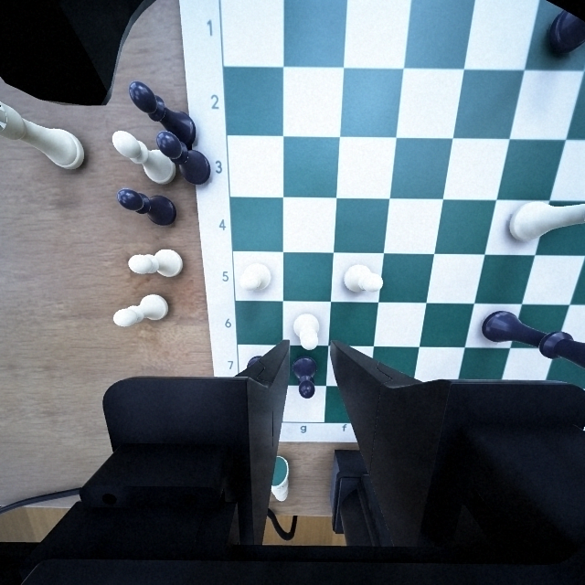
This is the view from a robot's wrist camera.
Q: distance from camera to the black cable located at x=76, y=491 in centimeters? A rough figure will do. Just the number.
A: 18
Q: how far away is the white chessman located at x=12, y=122 from the camera in this shot
(in centimeters) A rough figure will do. Just the number.
A: 9
Q: Report the point-to-point distance between the white pawn located at x=305, y=322 and the white chessman located at x=12, y=122. (in centimeters) A rough figure will do. Just the number.
A: 20
Q: Can you tell how far pixel x=541, y=64 is from the camera in centimeters? A rough figure will do. Just the number.
A: 11
Q: distance camera the white chess king located at x=531, y=218
(in centimeters) A rough figure will do. Just the number.
A: 12
Q: how far away is the white pawn located at x=305, y=322 from the camera in this shot
(in centimeters) A rough figure will do. Just the number.
A: 13
Q: Please tell me the depth of pixel x=143, y=251 as seen from the camera. (in centimeters) A rough figure will do. Just the number.
A: 14
Q: Can you tell how far pixel x=325, y=125 is from the camera in centimeters? A rough figure will do. Just the number.
A: 12
